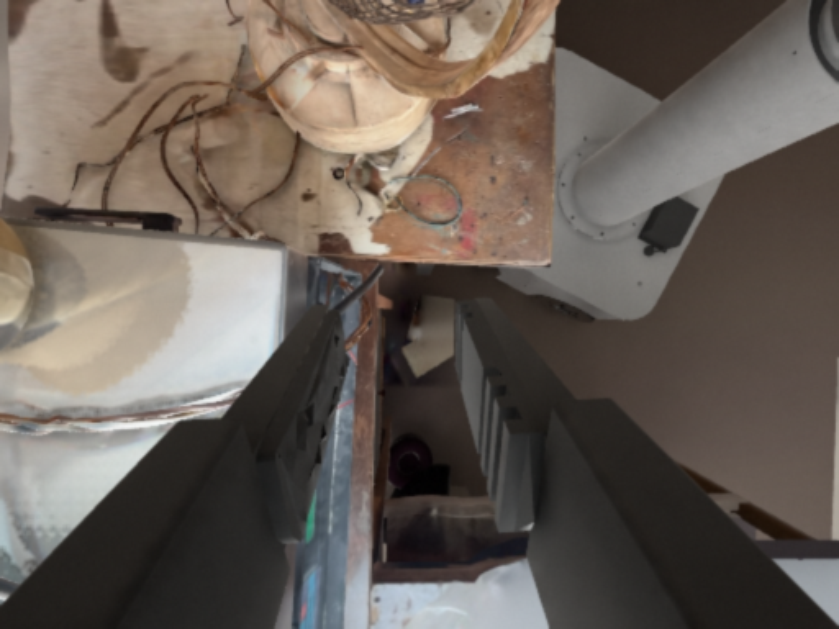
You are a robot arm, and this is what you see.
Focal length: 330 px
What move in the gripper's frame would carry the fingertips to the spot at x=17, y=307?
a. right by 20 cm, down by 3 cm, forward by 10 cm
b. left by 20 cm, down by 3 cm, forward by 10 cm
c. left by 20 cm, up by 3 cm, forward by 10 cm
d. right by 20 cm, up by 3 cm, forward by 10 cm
b
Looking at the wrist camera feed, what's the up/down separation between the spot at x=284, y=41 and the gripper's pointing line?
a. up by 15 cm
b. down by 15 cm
a
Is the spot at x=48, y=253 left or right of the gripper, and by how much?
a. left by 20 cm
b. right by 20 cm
a
